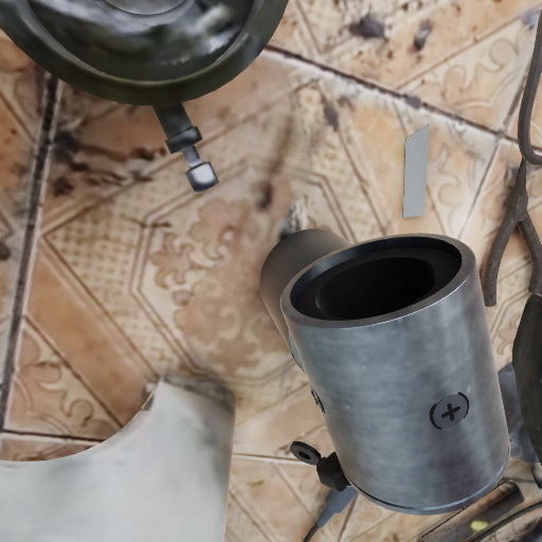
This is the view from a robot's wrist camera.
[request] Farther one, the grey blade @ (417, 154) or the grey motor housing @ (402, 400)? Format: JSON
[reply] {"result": "grey blade"}
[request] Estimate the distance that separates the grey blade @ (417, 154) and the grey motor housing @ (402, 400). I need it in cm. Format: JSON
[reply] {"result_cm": 20.5}
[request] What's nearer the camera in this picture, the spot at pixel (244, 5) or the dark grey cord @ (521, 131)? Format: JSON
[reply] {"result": "spot at pixel (244, 5)"}
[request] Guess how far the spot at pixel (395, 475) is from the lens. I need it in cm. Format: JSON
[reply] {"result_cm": 18.2}
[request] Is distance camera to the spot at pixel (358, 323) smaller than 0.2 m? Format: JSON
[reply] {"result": true}
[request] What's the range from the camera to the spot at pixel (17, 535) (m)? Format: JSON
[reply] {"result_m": 0.186}
